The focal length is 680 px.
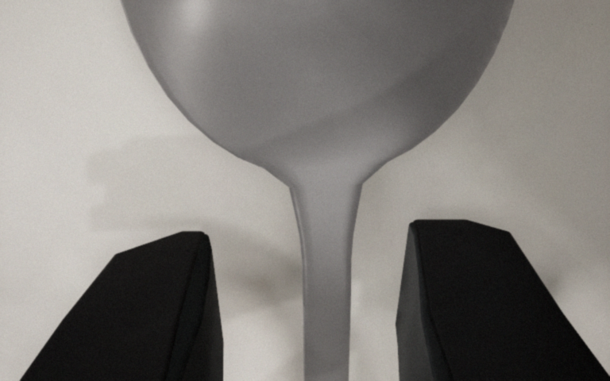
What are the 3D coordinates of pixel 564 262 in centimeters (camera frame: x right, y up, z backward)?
(3.6, -1.0, -9.4)

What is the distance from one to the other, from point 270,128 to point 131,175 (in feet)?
0.078

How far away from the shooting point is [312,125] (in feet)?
0.224

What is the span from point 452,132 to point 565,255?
0.026 metres

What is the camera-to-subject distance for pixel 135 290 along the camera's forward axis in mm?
72

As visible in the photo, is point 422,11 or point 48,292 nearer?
point 422,11

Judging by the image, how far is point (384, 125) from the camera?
69 millimetres

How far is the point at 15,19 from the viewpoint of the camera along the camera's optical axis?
7.2 cm

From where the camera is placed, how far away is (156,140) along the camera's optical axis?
0.081 meters

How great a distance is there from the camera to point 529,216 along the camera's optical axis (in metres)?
0.089

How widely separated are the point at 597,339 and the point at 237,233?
0.188ft

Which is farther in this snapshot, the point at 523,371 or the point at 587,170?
the point at 587,170

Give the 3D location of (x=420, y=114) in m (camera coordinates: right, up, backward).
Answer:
(0.012, 0.008, -0.069)

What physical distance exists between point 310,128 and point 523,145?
0.030 m

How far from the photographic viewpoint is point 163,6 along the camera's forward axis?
6.2 cm

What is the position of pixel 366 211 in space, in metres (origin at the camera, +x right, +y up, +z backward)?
(0.008, -0.003, -0.088)

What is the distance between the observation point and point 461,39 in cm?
6.5

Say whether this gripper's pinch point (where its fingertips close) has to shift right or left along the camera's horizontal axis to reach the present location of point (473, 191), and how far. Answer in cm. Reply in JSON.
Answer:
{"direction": "right", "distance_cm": 2.1}

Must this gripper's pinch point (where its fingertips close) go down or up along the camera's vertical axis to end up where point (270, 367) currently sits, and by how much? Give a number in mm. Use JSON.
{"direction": "down", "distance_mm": 17}

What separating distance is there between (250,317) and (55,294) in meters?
0.027

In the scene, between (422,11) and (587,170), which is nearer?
(422,11)

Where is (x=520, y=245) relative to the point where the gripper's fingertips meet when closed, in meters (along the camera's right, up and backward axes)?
(0.028, 0.002, -0.003)

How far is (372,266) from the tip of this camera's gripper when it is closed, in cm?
0.9

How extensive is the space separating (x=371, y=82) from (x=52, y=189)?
4.2cm

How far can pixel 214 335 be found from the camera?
0.261 feet
